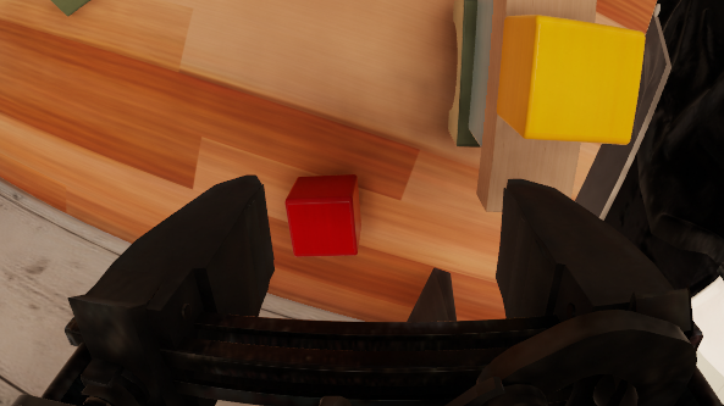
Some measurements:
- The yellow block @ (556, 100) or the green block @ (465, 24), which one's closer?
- The yellow block is closer to the camera.
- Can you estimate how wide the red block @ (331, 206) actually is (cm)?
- Somewhere near 3.4 cm.
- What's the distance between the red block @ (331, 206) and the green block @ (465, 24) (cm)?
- My estimate is 9.2 cm.
